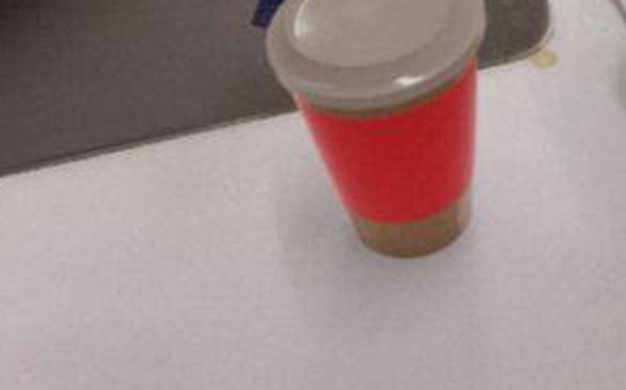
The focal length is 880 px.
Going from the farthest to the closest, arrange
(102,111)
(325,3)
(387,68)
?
(102,111) → (325,3) → (387,68)

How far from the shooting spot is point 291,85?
335mm

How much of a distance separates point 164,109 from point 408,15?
8.86 inches

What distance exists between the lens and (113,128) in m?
0.524

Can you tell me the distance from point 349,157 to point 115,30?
290 mm

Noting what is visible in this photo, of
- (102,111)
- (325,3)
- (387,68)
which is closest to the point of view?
(387,68)

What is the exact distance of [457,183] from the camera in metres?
0.384

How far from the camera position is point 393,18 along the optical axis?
1.116 ft

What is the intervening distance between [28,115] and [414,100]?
311 millimetres

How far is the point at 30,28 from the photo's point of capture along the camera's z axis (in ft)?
2.016

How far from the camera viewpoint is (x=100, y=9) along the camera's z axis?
610 mm

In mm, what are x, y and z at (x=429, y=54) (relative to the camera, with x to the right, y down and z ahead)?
(42, -51, 321)

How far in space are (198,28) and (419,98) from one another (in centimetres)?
27.6

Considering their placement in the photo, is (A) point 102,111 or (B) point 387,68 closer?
(B) point 387,68

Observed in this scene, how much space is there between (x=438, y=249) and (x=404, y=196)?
0.051m

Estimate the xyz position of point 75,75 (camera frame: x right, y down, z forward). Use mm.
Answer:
(-155, -78, 567)

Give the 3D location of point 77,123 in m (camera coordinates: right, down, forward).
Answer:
(-0.145, -0.044, 0.534)

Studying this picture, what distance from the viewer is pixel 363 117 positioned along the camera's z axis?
0.334m

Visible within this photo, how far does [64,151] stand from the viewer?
1.707 feet

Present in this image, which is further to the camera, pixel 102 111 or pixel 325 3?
pixel 102 111

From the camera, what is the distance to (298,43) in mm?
342
